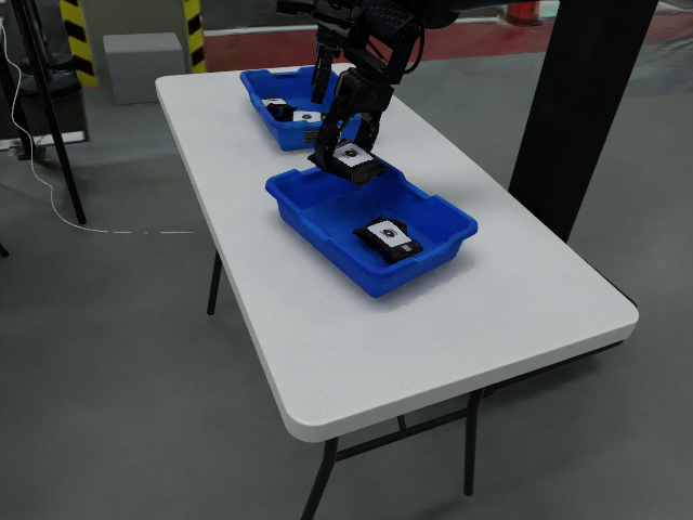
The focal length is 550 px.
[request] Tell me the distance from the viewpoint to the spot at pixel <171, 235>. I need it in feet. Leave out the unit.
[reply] 7.2
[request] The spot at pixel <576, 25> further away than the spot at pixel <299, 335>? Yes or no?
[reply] yes
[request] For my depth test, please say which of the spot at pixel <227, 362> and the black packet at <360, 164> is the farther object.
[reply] spot at pixel <227, 362>
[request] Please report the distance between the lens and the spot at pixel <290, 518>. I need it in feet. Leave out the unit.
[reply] 4.5
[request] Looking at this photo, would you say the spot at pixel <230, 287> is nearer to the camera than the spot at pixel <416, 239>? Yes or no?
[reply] no
